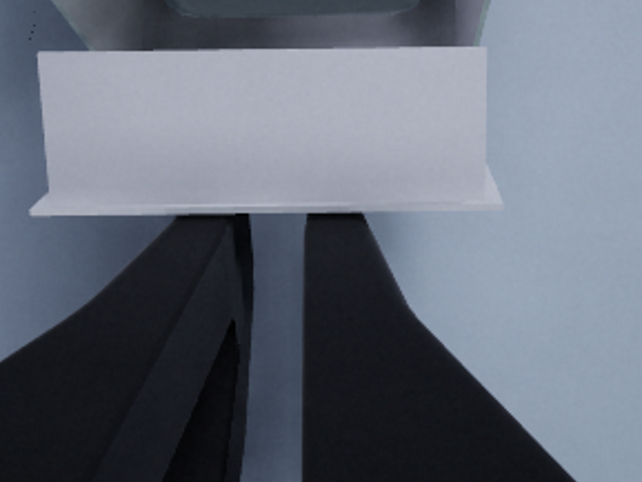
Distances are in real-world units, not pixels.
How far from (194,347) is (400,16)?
7.0cm

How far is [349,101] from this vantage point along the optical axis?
0.315 feet

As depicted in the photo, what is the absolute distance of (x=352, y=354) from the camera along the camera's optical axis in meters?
0.073

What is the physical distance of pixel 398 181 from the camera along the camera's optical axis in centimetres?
9.8

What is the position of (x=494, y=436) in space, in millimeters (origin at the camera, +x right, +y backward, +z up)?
(10, -63, -11)

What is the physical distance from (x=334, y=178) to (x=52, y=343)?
32mm

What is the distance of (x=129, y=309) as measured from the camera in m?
0.081

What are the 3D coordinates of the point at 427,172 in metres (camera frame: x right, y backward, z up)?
(0.009, -0.098, 0.006)

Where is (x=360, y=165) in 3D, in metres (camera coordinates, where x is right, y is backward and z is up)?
(0.003, -0.098, 0.007)

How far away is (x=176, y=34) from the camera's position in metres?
0.143

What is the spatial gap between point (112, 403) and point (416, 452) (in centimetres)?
1.9

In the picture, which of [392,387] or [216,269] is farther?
[216,269]

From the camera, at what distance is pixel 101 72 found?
96mm

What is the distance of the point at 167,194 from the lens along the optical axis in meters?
0.099

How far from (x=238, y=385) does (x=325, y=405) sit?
0.137 ft

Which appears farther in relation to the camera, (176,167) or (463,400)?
(176,167)

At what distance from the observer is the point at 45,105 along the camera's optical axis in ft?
0.319

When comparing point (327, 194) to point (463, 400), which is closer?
point (463, 400)

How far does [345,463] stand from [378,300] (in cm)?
2.2

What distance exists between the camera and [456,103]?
96 millimetres
